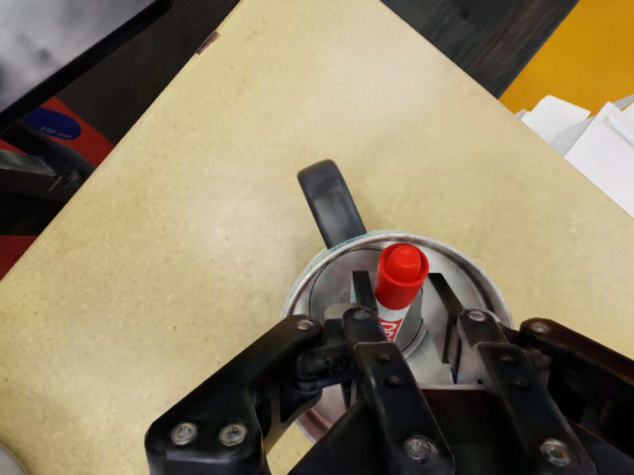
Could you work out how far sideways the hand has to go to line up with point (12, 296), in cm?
left 23.0 centimeters

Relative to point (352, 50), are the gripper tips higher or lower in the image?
lower

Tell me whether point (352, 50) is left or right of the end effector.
left

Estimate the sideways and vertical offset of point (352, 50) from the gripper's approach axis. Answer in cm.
left 1.4 centimeters / up 11.3 centimeters

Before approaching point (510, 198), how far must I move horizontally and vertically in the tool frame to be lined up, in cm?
right 8.9 centimeters / up 2.2 centimeters

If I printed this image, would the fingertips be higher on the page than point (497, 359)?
yes

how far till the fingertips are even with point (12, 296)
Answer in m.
0.068 meters

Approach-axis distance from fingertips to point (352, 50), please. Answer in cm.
12.0 centimeters

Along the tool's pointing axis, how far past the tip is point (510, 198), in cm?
9.0 centimeters

